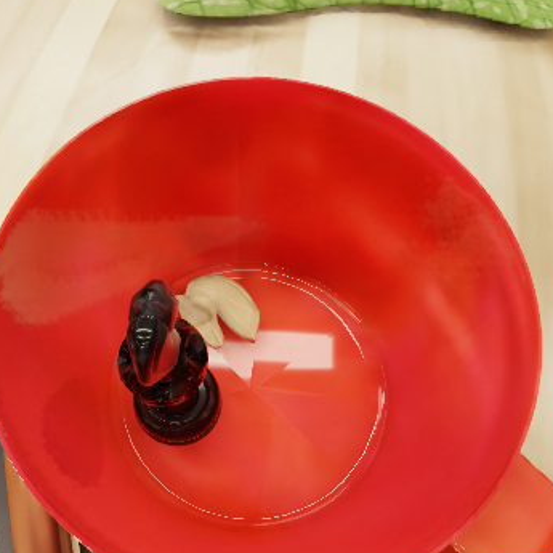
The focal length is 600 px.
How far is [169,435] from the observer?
0.185 metres

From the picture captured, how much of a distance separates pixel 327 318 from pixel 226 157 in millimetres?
70

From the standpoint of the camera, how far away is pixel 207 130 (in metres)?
0.180

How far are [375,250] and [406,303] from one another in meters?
0.021

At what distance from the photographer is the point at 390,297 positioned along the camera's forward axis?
0.676 feet

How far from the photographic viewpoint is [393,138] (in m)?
0.170

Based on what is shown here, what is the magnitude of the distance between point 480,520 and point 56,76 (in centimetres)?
26.5

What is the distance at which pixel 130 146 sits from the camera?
6.70 inches

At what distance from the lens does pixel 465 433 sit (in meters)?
0.158

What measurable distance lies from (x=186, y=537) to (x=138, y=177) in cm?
11.2

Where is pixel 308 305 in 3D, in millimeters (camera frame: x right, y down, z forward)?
(12, 11, 222)

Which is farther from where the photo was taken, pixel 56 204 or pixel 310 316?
pixel 310 316

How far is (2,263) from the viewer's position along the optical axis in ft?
0.454

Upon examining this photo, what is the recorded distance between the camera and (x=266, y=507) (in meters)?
0.187

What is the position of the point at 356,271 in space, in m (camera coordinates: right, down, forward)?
(0.029, -0.002, 0.213)
